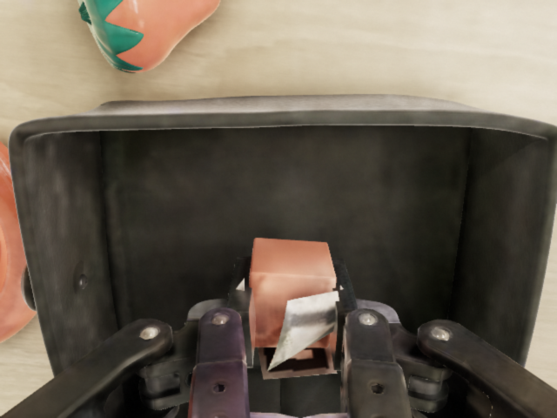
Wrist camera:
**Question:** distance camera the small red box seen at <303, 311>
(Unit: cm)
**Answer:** about 12.7 centimetres

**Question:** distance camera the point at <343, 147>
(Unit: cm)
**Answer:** about 18.2 centimetres

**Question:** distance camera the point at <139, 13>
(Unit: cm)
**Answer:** about 13.2 centimetres

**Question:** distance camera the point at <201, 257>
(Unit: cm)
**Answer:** about 19.4 centimetres

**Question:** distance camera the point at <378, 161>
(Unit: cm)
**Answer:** about 18.3 centimetres

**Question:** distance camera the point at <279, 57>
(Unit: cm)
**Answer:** about 17.5 centimetres

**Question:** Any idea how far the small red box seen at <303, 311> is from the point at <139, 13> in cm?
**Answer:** about 10.7 centimetres

